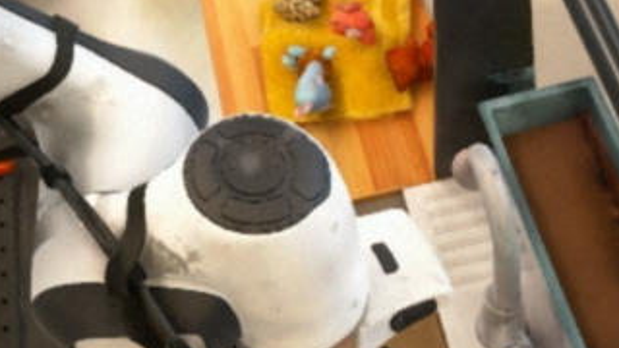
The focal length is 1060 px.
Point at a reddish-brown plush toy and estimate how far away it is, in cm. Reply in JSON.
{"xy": [411, 64], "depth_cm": 111.9}
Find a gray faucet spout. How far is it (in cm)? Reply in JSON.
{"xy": [469, 163], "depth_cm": 87.8}
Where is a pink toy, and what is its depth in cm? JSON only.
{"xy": [343, 26], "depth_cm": 114.3}
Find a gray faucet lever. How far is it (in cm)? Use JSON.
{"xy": [503, 337], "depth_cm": 90.6}
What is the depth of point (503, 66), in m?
0.933
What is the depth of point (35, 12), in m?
0.576
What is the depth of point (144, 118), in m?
0.591
